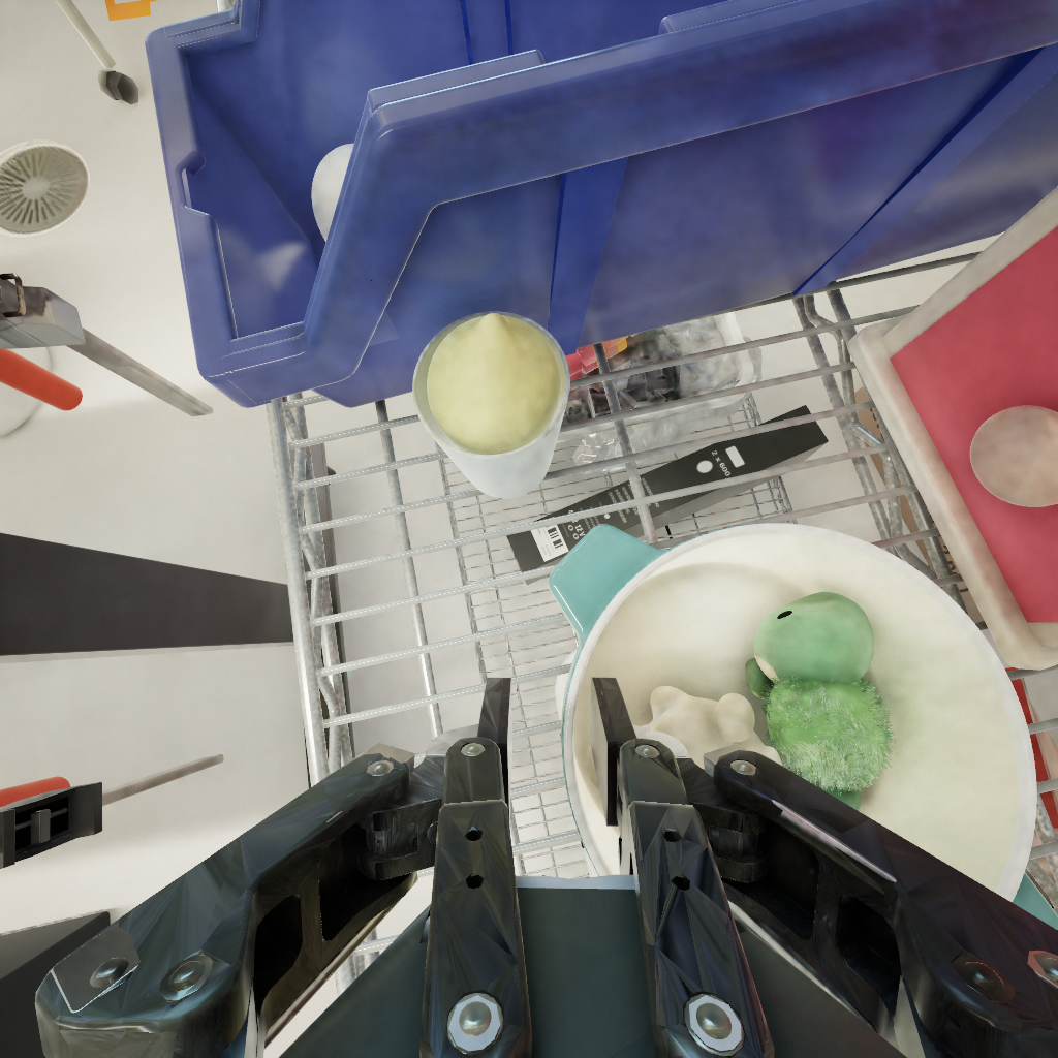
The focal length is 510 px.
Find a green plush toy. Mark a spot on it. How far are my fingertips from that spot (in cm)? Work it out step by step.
Where the fingertips would meet: pixel (552, 707), depth ≈ 15.7 cm
Green plush toy: pixel (846, 717), depth ≈ 16.6 cm
Ahead = object depth − fingertip depth = 16.6 − 15.7 = 0.9 cm
Right of the fingertips ≈ 9.6 cm
Down from the fingertips ≈ 0.7 cm
Straight-line distance = √(ahead² + right² + down²) = √(0.9² + 9.6² + 0.7²) = 9.7 cm
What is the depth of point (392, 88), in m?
0.10
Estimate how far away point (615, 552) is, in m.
0.15
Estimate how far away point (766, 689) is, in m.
0.19
